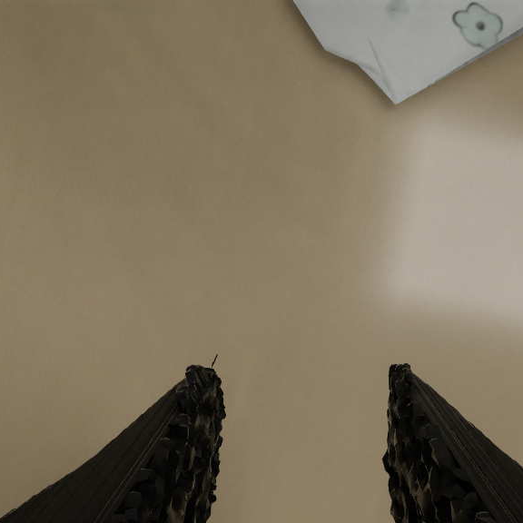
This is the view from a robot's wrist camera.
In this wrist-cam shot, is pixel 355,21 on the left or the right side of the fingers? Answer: right
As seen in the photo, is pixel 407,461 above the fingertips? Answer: no
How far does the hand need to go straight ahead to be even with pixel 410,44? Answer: approx. 13.6 cm
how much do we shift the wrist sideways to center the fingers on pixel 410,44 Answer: right: 3.9 cm
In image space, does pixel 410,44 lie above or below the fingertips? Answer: above
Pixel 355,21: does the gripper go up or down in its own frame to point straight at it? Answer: up
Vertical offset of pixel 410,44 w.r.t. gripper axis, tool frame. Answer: up: 4.3 cm
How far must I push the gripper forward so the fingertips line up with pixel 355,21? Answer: approx. 14.1 cm
